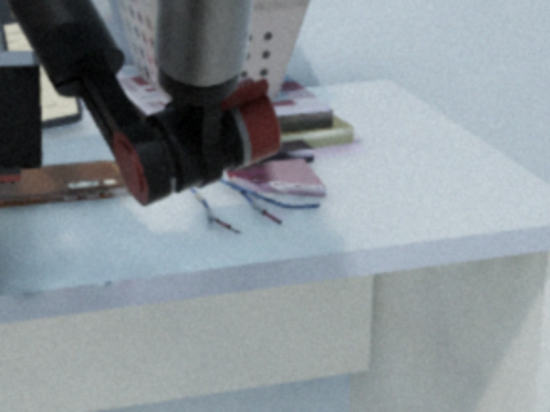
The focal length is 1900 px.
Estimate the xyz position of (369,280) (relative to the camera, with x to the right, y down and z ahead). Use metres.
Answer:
(0.107, 0.085, 2.172)

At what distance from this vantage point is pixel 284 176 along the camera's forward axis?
5.971 ft

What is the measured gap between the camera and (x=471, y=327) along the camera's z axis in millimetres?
1957

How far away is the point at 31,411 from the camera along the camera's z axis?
2.065 metres

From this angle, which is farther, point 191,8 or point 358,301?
point 358,301

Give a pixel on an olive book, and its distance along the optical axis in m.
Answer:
[326, 138], 1.921 m

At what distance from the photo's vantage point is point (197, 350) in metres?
2.118

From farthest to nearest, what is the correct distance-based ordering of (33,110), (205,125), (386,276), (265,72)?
(386,276)
(265,72)
(33,110)
(205,125)

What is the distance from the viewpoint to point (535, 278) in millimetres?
1820

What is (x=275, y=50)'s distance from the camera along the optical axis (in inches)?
74.92

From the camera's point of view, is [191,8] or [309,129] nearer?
[191,8]

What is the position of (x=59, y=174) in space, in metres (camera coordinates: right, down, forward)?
(-0.206, -0.030, 1.813)

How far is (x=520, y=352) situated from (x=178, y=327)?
1.369ft

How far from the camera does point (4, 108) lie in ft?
5.057

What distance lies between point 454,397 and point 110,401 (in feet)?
1.248

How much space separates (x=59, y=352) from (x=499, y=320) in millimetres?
484

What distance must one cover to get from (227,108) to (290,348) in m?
0.795

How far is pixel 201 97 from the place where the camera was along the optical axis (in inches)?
52.50
